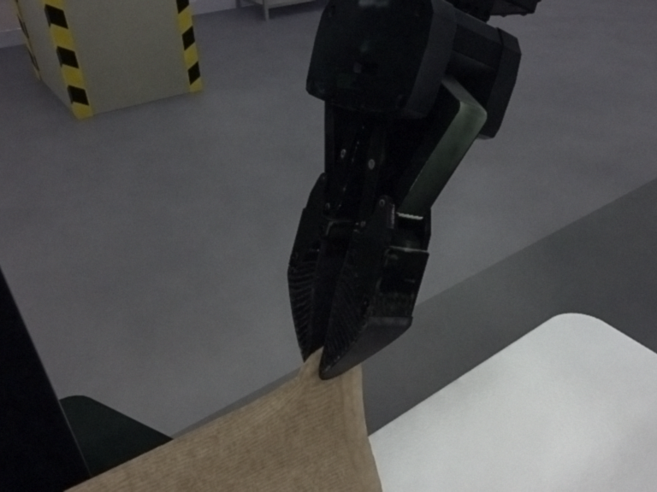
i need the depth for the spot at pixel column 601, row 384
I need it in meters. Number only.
0.53
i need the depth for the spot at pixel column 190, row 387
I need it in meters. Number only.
1.59
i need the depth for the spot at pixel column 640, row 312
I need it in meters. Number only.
1.77
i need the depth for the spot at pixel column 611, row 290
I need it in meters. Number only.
1.86
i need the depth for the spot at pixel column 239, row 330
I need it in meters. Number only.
1.76
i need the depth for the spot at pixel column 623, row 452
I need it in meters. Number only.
0.47
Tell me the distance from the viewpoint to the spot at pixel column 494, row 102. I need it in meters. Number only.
0.25
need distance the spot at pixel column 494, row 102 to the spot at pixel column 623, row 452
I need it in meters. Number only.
0.36
